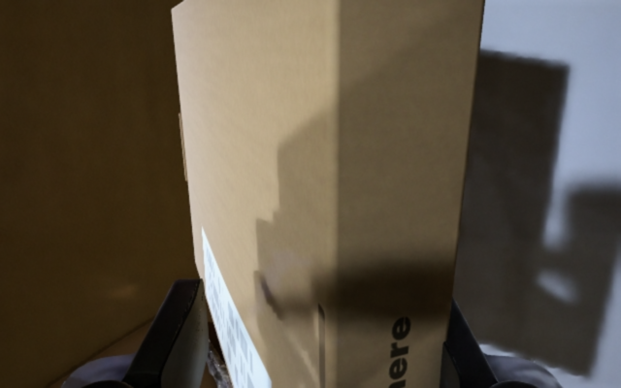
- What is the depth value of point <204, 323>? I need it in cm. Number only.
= 11.2
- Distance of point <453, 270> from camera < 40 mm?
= no
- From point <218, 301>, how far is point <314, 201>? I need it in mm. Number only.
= 154
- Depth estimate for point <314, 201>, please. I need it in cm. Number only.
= 7.5
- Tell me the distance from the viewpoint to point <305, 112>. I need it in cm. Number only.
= 7.4
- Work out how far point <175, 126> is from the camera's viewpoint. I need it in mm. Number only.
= 404
